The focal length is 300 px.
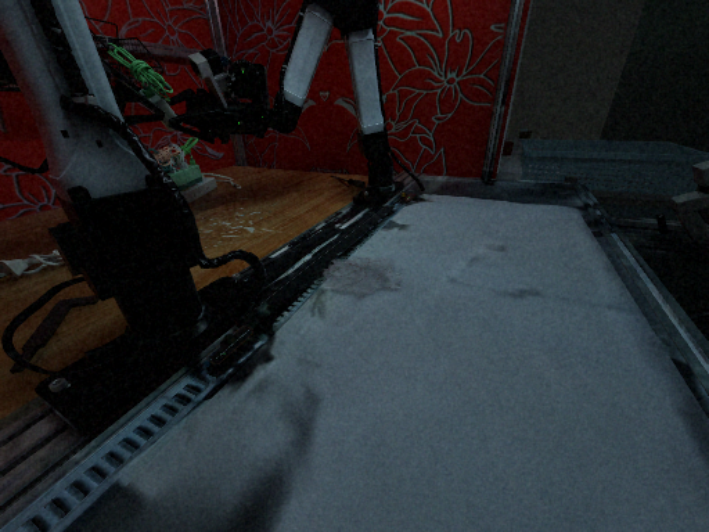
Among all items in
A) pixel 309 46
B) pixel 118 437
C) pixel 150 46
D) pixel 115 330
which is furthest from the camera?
pixel 150 46

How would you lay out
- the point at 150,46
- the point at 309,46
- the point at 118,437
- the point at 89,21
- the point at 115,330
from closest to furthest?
the point at 118,437
the point at 115,330
the point at 309,46
the point at 89,21
the point at 150,46

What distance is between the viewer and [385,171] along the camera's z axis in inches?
29.16

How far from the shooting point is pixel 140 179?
25.1cm

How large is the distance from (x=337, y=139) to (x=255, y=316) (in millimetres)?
935

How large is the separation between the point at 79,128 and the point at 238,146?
119.0 cm

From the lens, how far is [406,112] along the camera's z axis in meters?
0.974

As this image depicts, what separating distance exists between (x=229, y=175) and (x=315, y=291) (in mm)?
879

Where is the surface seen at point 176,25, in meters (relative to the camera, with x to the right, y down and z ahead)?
(-0.594, -0.801, 0.998)

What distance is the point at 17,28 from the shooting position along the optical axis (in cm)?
18.5

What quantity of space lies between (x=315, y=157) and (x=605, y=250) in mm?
986

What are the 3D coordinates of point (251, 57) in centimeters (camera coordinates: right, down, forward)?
(-38.4, -77.6, 111.4)

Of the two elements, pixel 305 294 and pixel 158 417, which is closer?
pixel 158 417

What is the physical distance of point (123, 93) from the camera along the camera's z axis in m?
0.429

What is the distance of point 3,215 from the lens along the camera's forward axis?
725 millimetres

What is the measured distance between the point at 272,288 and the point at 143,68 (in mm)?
418

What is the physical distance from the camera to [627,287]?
0.394 m

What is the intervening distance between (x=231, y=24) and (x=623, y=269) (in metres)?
1.386

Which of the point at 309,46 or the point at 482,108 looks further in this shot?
the point at 482,108

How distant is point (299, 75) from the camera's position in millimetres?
624

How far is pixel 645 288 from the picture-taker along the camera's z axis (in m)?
0.385

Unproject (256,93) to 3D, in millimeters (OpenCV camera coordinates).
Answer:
(-206, -363, 631)
